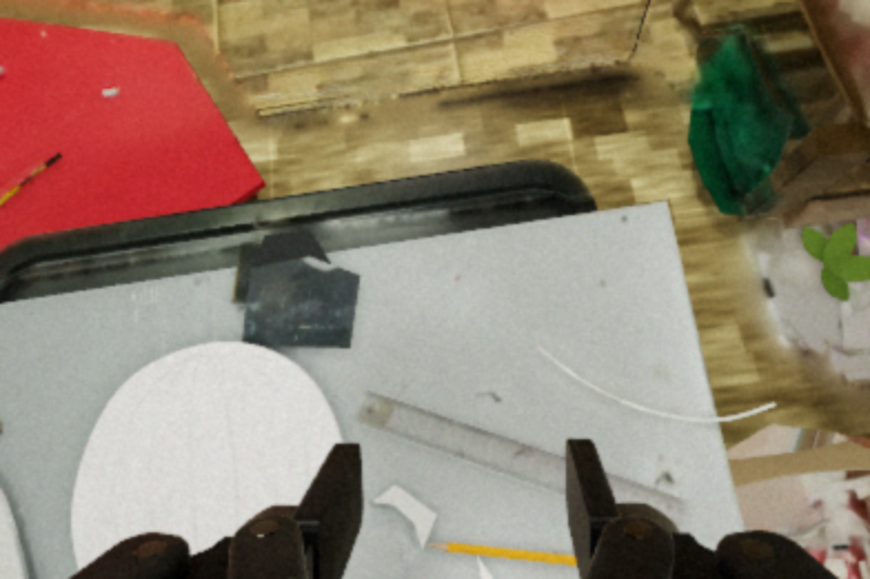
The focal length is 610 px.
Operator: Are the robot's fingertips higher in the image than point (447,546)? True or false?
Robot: true
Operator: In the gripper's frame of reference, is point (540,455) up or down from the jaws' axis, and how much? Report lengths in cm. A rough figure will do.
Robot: down 18 cm
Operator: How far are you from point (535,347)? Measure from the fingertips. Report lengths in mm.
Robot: about 445 mm
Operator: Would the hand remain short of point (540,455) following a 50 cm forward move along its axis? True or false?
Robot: false
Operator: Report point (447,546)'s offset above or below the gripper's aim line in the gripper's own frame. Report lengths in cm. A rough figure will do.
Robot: down 25 cm
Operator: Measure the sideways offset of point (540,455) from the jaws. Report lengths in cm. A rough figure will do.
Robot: right 5 cm
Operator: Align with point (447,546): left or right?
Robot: left
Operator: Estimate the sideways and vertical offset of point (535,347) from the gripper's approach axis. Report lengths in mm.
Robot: right 50 mm, then down 92 mm
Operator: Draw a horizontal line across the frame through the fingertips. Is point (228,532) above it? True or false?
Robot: false
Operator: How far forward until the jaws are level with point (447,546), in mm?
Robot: about 361 mm
